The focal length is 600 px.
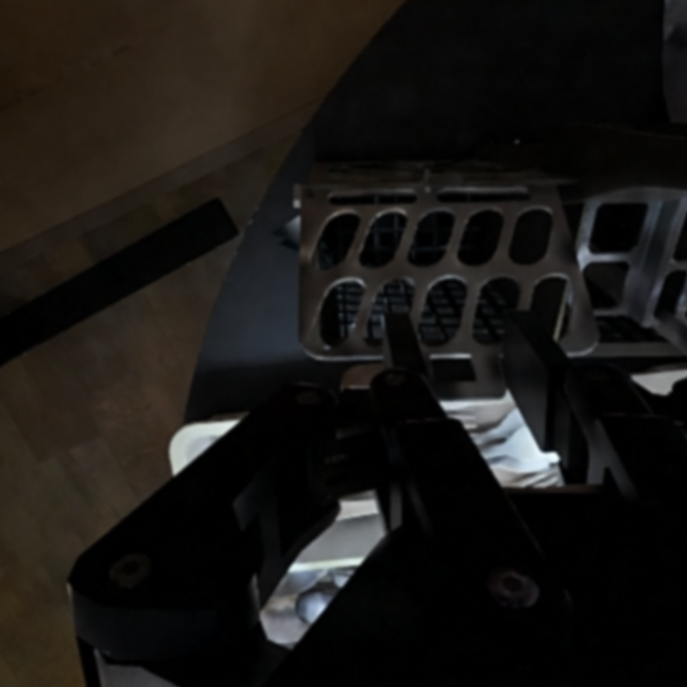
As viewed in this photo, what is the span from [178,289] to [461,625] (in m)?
1.098

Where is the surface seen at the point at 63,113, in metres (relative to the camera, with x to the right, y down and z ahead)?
(-0.500, -0.413, 0.994)

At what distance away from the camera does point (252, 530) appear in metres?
0.105

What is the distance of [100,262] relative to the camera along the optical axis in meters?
1.074

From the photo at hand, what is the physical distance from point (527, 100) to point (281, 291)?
0.605 feet

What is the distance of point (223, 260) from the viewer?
109.5 centimetres

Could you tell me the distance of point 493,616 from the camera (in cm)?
6.9

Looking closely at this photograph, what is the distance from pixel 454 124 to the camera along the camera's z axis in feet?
1.101

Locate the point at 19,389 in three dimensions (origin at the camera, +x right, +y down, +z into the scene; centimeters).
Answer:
(-64.0, 8.0, 117.5)

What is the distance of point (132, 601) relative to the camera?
3.01 inches

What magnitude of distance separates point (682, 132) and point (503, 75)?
6.34 inches

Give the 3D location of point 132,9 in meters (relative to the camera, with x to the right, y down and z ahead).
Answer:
(-0.364, -0.577, 0.937)

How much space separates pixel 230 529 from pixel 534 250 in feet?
0.694

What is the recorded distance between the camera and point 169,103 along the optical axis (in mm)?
991

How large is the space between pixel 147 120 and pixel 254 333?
792mm

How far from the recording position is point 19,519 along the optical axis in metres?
1.271

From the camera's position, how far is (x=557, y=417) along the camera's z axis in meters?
0.135
